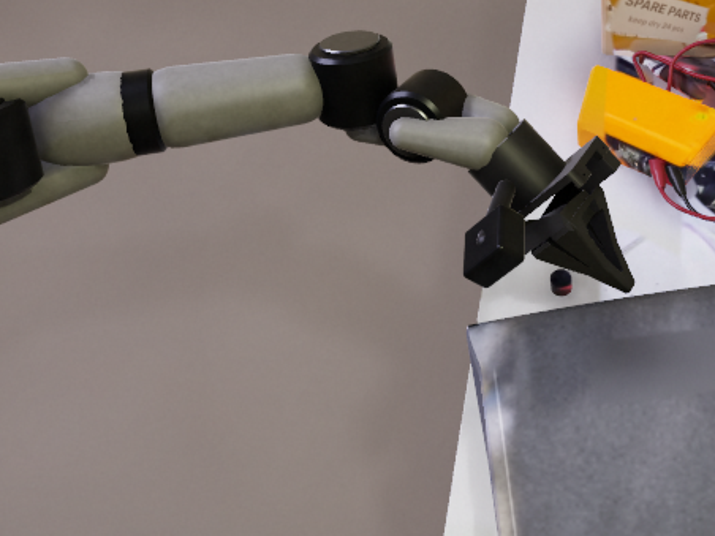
Where along the depth axis is the orange multimeter at (673, 122), counting from the camera? Use centimeters. Leave out the unit.
97.4
Could you estimate how far the surface at (244, 81) is from the camera? Use centimeters. Leave out the unit.
83.2
I'd like the distance from the camera to the surface at (502, 342). Use centimeters. Leave out the unit.
82.0
The surface at (711, 64) vs the surface at (622, 489), which is nearer the lens?
surface at (622, 489)
Tell me the distance from the viewpoint to the surface at (597, 484). Use centimeters. Leave out the unit.
74.9
How much distance separates the camera from the surface at (692, 214)? Use centimeters. Leave out the unit.
92.1
how far away is the surface at (208, 89) from the camera in this shot
Use centimeters. Leave out the unit.
83.0
